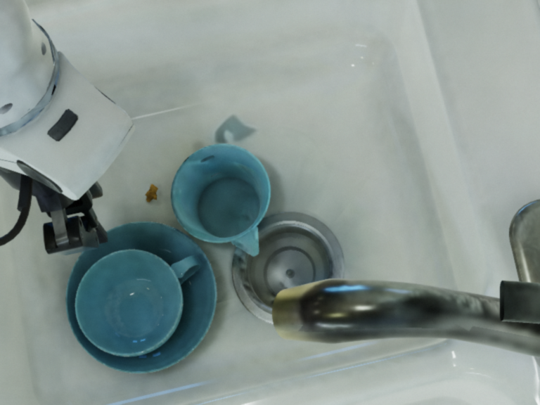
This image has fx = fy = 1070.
I want to know how far the surface at (328,196) is from the camera. Report lengths in inches.
It's about 42.0 inches away.
Please tell me the depth of the blue cup seen at (117,316) as seen from the camera. Report lengths in inches.
I'd estimate 41.1 inches.
Measure how far the surface at (460,177) and the blue cup seen at (117,316) are from each other. Report lengths in inches.
approx 14.7 inches
quick check: the surface at (460,177) or the surface at (288,250) closer to cam?
It's the surface at (460,177).
